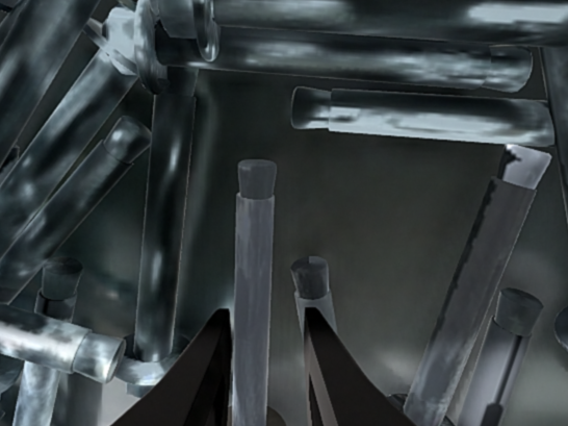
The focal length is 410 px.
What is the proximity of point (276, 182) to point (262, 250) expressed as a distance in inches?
0.70

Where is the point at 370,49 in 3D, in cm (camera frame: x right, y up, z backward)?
(1.7, 3.3, -7.8)

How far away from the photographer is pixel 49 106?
0.104 metres

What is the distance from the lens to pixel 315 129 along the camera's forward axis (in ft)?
0.328

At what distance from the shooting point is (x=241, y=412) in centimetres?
11.6

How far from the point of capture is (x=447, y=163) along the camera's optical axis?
100mm

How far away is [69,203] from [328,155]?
0.065m

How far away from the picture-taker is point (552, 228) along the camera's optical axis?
104 mm

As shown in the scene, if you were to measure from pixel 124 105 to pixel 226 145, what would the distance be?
2.8 cm

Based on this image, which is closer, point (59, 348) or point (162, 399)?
point (162, 399)

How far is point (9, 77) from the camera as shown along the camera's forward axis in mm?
68

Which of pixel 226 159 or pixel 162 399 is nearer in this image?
pixel 162 399

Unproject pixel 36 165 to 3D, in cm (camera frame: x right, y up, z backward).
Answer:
(-5.5, 1.1, -8.8)

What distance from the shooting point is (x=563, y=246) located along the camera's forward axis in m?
0.106

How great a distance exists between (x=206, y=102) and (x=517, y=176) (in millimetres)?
75

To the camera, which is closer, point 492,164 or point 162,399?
point 162,399

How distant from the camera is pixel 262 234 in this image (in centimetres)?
10.1

